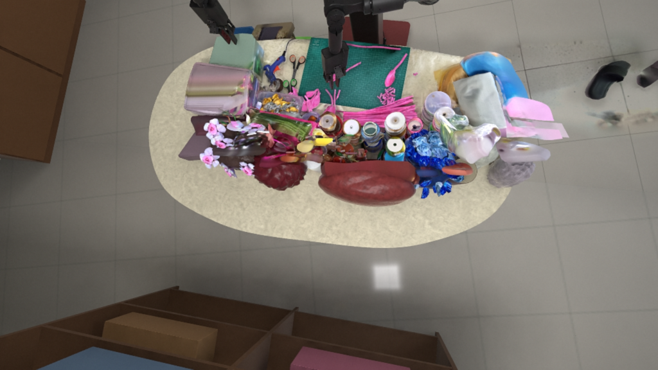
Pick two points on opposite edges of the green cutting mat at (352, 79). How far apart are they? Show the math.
True size ≈ 29.9 cm
Endpoints: (349, 106), (358, 41)
Size in pixels = √((358 − 349)² + (106 − 41)²) = 66 px
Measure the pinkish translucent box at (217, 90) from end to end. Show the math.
True size ≈ 29.0 cm
Endpoints: (187, 86), (254, 96)
Size in pixels = √((254 − 187)² + (96 − 86)²) = 68 px
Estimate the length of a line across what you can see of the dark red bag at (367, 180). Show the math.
True size ≈ 33.4 cm
Endpoints: (321, 172), (415, 189)
Size in pixels = √((415 − 321)² + (189 − 172)²) = 96 px
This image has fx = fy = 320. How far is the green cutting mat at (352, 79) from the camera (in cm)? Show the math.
Depth = focal length × true size ÷ size in pixels = 320 × 29.9 ÷ 66 = 145.0 cm
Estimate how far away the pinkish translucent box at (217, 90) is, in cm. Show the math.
Depth = focal length × true size ÷ size in pixels = 320 × 29.0 ÷ 68 = 136.5 cm
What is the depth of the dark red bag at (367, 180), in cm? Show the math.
Depth = focal length × true size ÷ size in pixels = 320 × 33.4 ÷ 96 = 111.3 cm
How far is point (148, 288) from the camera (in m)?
2.220
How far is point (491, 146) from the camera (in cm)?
98.9
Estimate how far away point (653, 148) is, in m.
1.795
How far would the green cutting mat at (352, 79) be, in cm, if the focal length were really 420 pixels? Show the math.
Depth = focal length × true size ÷ size in pixels = 420 × 29.9 ÷ 66 = 190.3 cm
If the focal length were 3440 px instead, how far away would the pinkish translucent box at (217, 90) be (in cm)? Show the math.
Depth = focal length × true size ÷ size in pixels = 3440 × 29.0 ÷ 68 = 1467.1 cm
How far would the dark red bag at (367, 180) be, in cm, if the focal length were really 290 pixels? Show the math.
Depth = focal length × true size ÷ size in pixels = 290 × 33.4 ÷ 96 = 100.9 cm
